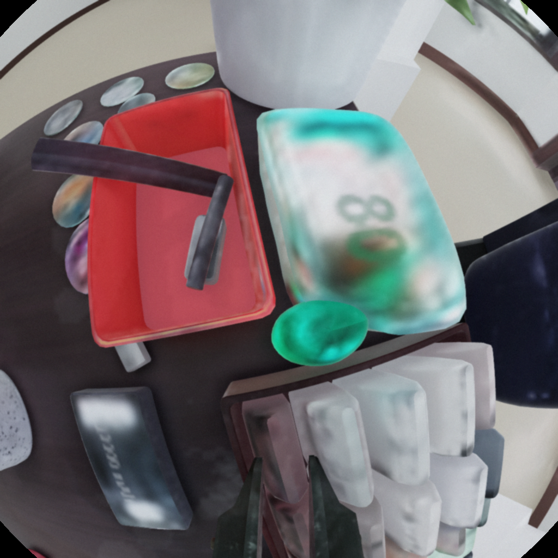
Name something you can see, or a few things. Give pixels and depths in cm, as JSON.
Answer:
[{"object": "dark grey box", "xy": [108, 415], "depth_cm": 11.4}, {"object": "pale green oval disc", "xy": [193, 72], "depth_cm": 20.1}, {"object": "long dark bar", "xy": [171, 169], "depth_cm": 13.1}]

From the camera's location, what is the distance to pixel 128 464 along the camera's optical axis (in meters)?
0.11

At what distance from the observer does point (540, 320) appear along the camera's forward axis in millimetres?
258

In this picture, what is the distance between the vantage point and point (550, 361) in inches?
9.18

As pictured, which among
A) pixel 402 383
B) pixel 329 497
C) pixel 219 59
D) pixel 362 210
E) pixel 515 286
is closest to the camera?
pixel 329 497

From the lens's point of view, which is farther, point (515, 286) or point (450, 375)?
point (515, 286)

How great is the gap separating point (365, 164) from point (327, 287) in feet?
0.23

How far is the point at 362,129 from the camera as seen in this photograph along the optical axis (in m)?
0.13

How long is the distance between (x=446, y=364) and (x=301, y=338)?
7.0cm

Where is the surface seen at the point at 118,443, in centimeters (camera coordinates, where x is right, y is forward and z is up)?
(-9.8, 11.0, -10.0)

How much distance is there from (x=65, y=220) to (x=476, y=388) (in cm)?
30.2

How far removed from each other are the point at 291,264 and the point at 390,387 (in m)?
0.07

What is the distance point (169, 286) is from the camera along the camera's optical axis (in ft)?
0.50

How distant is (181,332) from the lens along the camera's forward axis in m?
0.10

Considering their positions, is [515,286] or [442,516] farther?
[515,286]

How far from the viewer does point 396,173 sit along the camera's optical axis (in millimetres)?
122

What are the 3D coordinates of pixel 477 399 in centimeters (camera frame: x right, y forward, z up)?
(10.2, 9.2, -6.2)

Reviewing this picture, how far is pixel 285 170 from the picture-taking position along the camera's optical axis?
0.390 feet
